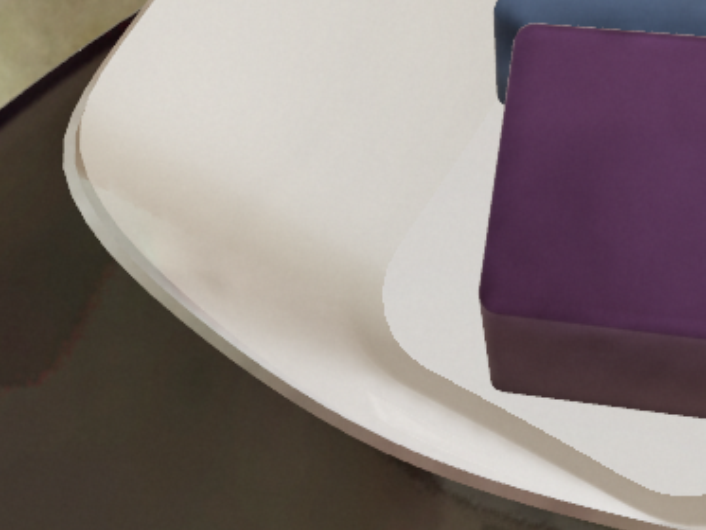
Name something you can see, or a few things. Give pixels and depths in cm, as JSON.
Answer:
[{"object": "purple box", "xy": [691, 269], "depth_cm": 16.4}]

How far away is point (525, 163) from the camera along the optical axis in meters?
0.17

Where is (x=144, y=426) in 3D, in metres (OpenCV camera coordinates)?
(-0.060, 0.047, 0.272)

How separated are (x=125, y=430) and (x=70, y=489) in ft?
0.07

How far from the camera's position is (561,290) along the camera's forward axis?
0.548 feet

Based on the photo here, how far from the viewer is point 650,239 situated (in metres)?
0.17

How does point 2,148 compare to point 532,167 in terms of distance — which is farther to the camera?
point 2,148

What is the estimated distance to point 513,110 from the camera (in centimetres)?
17.9

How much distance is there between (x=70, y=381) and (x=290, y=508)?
7.7 centimetres

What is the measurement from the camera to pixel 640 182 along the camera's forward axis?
0.559 ft

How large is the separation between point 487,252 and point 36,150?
7.28 inches

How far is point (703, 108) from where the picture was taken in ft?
0.57

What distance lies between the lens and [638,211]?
169mm

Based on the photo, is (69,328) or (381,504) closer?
(381,504)

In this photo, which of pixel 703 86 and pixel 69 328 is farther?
pixel 69 328

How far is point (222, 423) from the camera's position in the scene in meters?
0.27

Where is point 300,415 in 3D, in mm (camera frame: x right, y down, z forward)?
(-15, 43, 265)

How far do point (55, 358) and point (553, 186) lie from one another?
0.17 m
